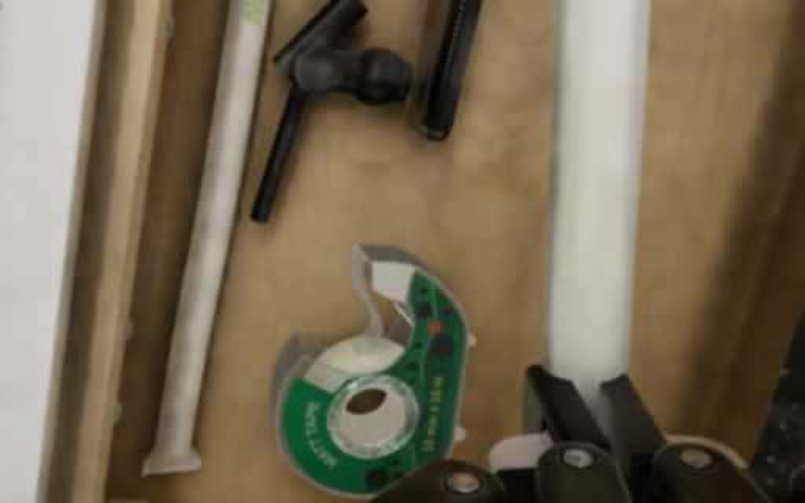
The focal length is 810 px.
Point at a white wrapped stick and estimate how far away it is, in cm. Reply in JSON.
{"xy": [613, 123], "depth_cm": 14.3}
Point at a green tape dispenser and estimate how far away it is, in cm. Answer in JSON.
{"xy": [382, 451], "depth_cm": 31.3}
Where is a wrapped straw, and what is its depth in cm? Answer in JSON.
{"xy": [247, 18], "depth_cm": 27.0}
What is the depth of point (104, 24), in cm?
19.9
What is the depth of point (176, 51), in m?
0.28
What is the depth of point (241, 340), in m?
0.31
